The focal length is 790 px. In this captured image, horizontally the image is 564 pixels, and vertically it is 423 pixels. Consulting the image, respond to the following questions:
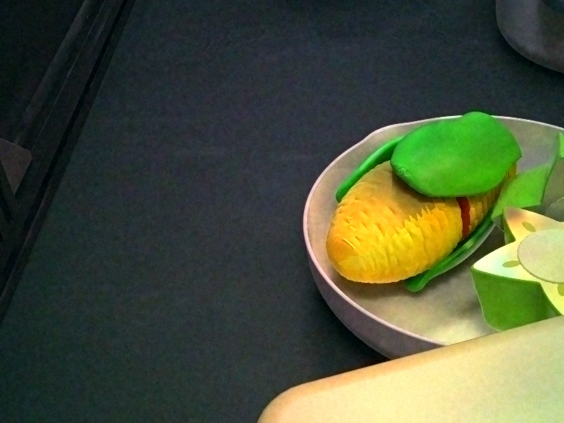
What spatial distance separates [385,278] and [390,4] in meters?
0.246

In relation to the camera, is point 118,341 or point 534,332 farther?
point 118,341

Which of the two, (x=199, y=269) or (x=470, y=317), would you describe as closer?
(x=470, y=317)

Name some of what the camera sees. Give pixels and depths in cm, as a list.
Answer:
- green vegetable [467, 159]: 25.3 cm

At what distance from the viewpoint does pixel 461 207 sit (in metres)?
0.261

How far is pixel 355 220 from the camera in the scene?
9.84 inches

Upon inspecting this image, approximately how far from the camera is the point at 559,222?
0.241 meters

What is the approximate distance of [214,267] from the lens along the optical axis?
0.295 m

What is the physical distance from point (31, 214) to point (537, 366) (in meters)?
0.257

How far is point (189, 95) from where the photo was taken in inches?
15.60

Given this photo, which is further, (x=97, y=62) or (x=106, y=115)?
(x=97, y=62)

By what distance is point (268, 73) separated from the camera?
0.407m

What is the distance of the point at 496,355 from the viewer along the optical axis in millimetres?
110

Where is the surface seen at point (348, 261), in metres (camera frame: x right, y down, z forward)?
(0.021, 0.016, 0.250)

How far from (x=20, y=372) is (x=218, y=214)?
98 millimetres

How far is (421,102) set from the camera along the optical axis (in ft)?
1.214

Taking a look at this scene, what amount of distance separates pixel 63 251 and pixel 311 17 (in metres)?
0.216

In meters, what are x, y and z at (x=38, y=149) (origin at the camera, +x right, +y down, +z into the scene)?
(-0.103, -0.026, 0.335)
